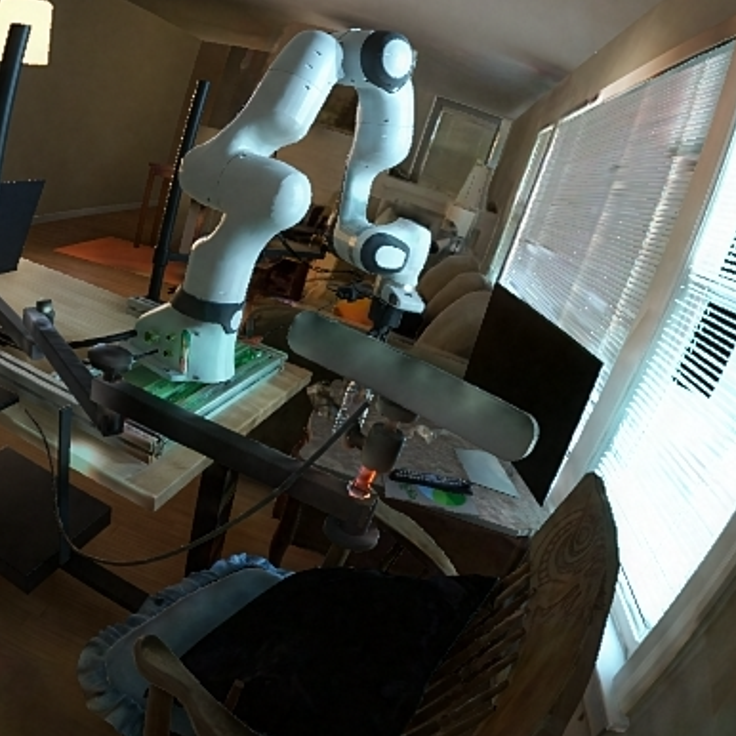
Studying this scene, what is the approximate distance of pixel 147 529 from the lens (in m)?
1.624

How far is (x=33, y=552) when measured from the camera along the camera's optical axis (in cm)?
114.9

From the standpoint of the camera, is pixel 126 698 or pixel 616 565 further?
pixel 126 698

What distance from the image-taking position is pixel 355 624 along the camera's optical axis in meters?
0.670

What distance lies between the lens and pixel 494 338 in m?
1.552

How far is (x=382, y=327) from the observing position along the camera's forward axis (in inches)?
48.33

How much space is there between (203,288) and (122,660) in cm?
60.1

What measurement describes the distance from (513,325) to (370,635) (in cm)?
99.9

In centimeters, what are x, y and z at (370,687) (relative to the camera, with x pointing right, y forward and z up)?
(0.4, 56.3, -35.9)

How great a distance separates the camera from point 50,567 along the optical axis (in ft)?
3.841

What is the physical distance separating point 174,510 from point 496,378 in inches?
44.02

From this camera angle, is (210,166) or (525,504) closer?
(210,166)

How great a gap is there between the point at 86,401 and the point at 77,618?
1.094 m

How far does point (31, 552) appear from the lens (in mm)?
1146

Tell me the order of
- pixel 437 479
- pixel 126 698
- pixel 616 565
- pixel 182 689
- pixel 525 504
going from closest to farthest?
pixel 182 689, pixel 616 565, pixel 126 698, pixel 437 479, pixel 525 504

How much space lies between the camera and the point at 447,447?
1.551 m

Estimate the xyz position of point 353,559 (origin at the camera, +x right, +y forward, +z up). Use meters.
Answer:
(-0.036, 1.358, -0.481)

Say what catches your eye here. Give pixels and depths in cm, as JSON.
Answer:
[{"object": "black cloth", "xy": [298, 635], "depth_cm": 66.3}, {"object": "thin dark screen", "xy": [527, 340], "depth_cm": 137.1}]
